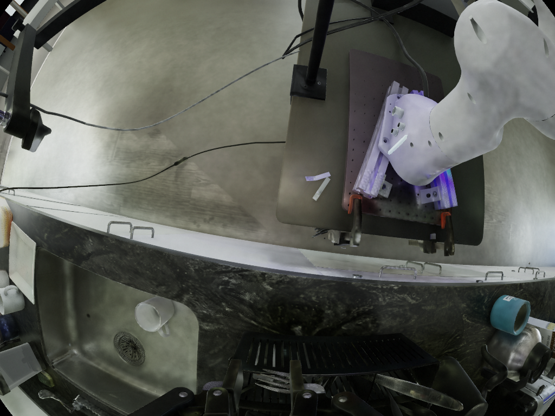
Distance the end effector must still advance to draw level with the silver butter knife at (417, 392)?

approx. 0.9 in

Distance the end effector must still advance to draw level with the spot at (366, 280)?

approx. 9.7 in

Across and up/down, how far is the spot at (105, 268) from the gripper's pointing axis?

left: 13.2 in, up: 0.6 in

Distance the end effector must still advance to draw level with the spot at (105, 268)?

approx. 9.0 in

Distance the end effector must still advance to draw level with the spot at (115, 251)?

approx. 9.0 in

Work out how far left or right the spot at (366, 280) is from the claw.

right: 6.6 in

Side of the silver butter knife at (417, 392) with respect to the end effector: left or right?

right

